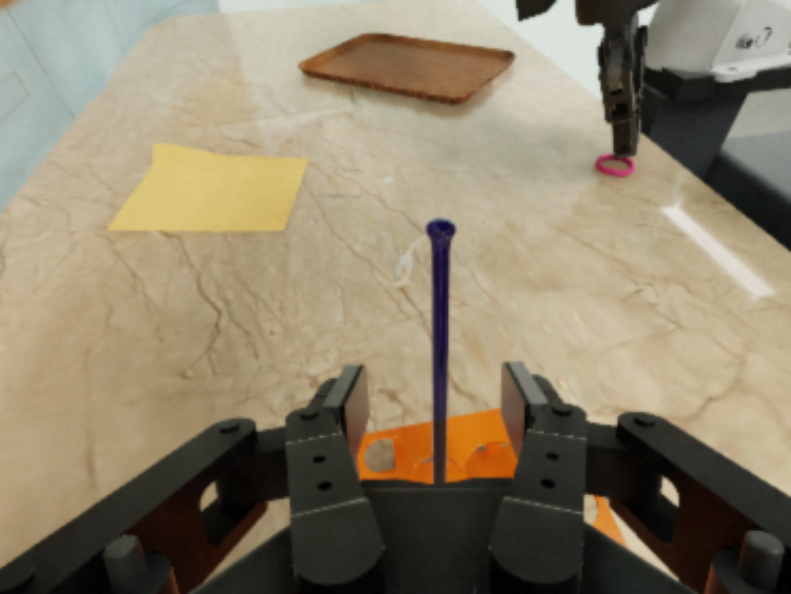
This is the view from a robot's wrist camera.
Tell me whether the jaws would still fall short of the yellow cloth at <168, 193> once pushed 400 millimeters along their axis. Yes or no?
Answer: No
how much up/down does the arm need to go, in the tool frame, to face the yellow cloth at <168, 193> straight on
Tell me briefly.
Answer: Nudge it 76 millimeters up.
How far apart are the fingertips and the spot at pixel <749, 432>? Tell me briefly.
Answer: 218 millimeters, roughly.
does the gripper need to shift left to line up with the yellow cloth at <168, 193>
Yes or no?
Answer: Yes
Should the end effector go left or right so it's aligned with the spot at pixel <83, 322>? Tell me briefly.
Answer: Hmm, left.
Ignoring left-right and up-down, how far ahead of the fingers along the gripper's pointing direction is the spot at pixel <83, 322>? Tell me briefly.
Answer: About 170 millimeters along the axis.
